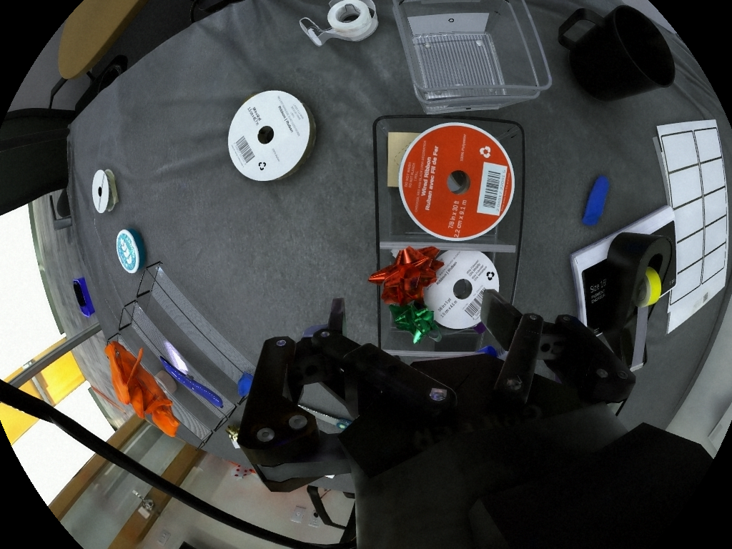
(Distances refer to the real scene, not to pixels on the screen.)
Prompt: Estimate the distance that separates the point at [212, 26] and the point at [258, 324].
Response: ~431 mm.

Prompt: Along the viewing direction, how far away is the point at [460, 307]?
Response: ~255 mm.

Prompt: Is the red bow seen at [402, 286] less than 400 mm from the camera? True or false?
Response: True.

Prompt: How far does the black tape dispenser seen at [627, 340] lie from the point of view of this shot?
Response: ~203 mm.

Prompt: What depth does the camera see the point at [268, 376] at?
Response: ~85 mm.

Prompt: I want to know how far the black mug seen at [591, 68] is from the camera.
Response: ~140 mm.

